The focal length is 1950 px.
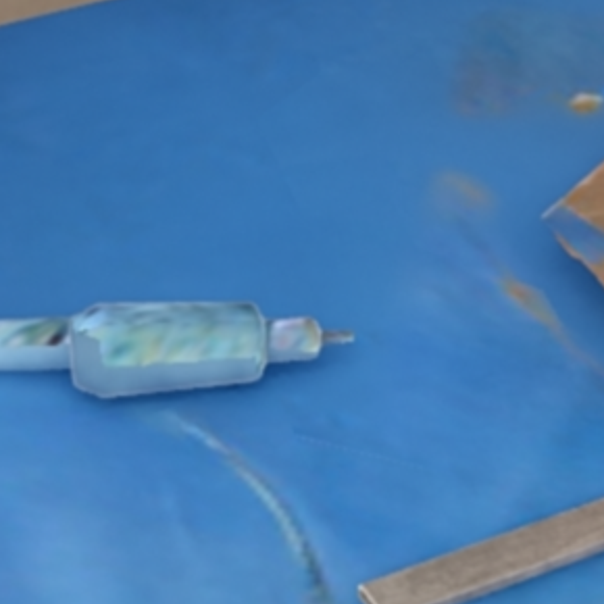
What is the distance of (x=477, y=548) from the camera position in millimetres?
1360

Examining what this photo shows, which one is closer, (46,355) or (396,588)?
(396,588)

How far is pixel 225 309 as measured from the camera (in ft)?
4.911

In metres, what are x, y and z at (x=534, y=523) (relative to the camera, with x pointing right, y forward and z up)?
(0.164, 1.381, -0.157)

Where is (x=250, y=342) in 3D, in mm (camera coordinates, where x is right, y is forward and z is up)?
(-39, 1486, -31)

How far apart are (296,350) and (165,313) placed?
107 mm

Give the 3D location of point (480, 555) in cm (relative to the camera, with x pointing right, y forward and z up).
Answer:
(12.4, 135.5, -17.6)

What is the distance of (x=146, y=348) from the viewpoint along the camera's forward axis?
1.470m

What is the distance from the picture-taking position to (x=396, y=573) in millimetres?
1340

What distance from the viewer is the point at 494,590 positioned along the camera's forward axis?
1341mm

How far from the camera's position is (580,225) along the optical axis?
159.0cm

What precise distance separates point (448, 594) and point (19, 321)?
0.426 metres

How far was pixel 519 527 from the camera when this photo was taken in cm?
137.8

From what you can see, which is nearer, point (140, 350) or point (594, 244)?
point (140, 350)

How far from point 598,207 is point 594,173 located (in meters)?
0.060

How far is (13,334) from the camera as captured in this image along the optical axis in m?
1.523

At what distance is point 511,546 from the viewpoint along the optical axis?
136.2 centimetres

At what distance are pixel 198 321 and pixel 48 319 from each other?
0.129 m

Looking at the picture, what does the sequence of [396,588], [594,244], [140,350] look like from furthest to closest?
[594,244] > [140,350] > [396,588]

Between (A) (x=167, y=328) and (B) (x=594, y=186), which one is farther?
(B) (x=594, y=186)

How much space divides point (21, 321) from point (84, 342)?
0.086m

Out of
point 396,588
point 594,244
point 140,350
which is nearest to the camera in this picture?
point 396,588

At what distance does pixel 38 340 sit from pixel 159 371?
10.9 centimetres
